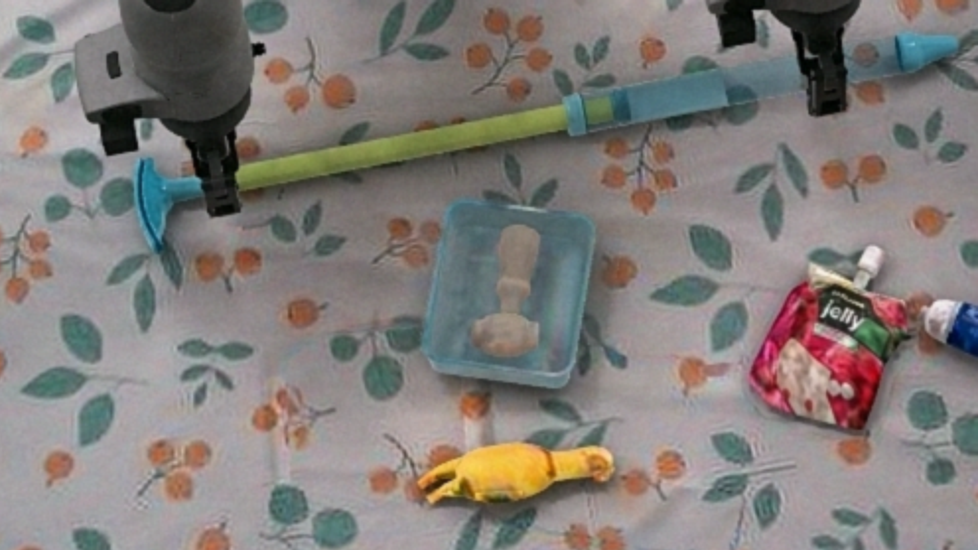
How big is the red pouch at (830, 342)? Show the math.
Actual size: about 12.9 cm
Opposite edges: (799, 415), (864, 268)
Size in the image = sqrt((864 - 799)^2 + (415 - 268)^2) = 161 px
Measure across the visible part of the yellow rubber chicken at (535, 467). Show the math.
Actual size: about 13.0 cm
Opposite edges: (442, 486), (611, 452)
Size in the image = sqrt((611 - 442)^2 + (486 - 452)^2) = 172 px
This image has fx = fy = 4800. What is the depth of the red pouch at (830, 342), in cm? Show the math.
Distance from the camera = focal length * actual size / size in the image = 4800 * 12.9 / 161 = 384.6 cm
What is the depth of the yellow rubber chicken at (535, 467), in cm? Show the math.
Distance from the camera = focal length * actual size / size in the image = 4800 * 13.0 / 172 = 362.8 cm
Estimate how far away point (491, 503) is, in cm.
360.4
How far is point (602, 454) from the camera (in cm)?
360.8
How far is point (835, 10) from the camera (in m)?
3.559
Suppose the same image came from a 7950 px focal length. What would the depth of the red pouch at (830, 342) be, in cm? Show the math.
Distance from the camera = focal length * actual size / size in the image = 7950 * 12.9 / 161 = 637.0 cm
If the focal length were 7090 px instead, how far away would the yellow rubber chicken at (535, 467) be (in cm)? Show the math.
Distance from the camera = focal length * actual size / size in the image = 7090 * 13.0 / 172 = 535.9 cm
